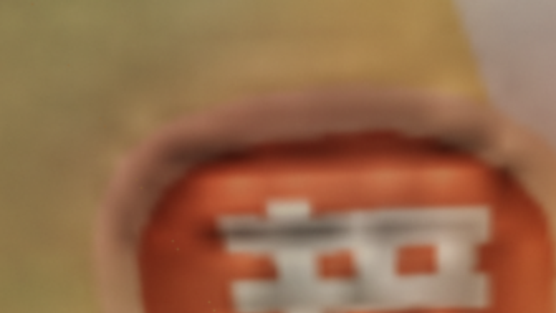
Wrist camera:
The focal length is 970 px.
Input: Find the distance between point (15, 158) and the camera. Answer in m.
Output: 0.056 metres
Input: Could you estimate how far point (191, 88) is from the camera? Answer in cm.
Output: 5.4 centimetres
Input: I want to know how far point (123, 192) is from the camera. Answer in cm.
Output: 5.6 centimetres
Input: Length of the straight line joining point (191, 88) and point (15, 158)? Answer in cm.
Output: 1.1 centimetres
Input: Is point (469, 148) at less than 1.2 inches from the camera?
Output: no
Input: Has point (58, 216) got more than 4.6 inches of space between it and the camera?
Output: no
